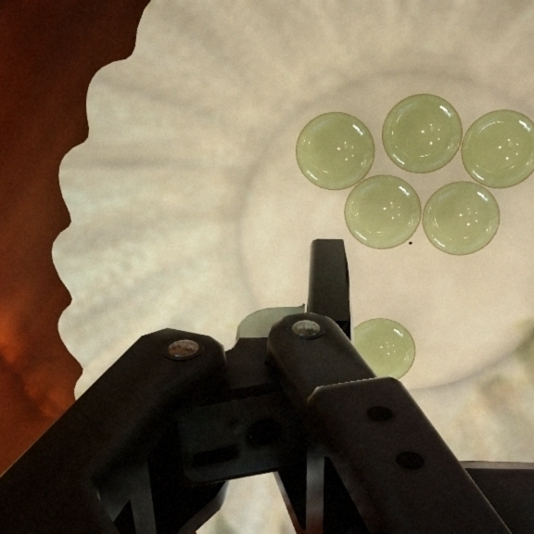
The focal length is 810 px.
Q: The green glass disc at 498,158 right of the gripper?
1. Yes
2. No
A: 1.
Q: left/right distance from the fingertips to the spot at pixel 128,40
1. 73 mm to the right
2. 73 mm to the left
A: 2.
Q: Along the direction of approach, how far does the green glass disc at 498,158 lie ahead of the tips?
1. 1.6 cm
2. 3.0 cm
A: 2.
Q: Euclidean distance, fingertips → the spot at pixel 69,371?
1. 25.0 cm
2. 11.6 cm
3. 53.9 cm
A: 2.
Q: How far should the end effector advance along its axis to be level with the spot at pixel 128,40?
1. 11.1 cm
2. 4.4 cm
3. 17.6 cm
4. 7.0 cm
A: 2.
